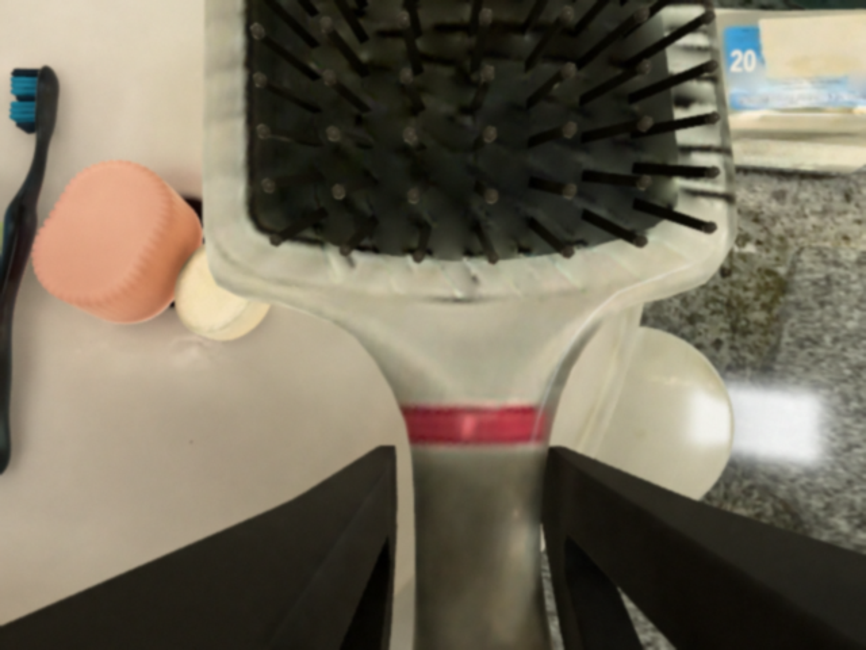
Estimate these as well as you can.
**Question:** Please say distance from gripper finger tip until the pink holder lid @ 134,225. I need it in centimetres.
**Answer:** 19.1 centimetres.

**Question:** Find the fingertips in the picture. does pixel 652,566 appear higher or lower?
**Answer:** Pixel 652,566 is lower in the picture.

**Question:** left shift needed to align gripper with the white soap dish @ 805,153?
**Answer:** No

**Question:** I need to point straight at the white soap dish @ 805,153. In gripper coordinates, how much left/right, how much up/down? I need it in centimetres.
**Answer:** Move the gripper 16.7 centimetres right and 5.1 centimetres up.

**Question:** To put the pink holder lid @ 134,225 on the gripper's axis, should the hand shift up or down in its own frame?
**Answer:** You'd move up.

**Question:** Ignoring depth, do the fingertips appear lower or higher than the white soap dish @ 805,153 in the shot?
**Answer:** The fingertips are lower in the shot.

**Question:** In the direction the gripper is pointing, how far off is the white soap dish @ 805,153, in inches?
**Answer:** It's 7.2 inches.

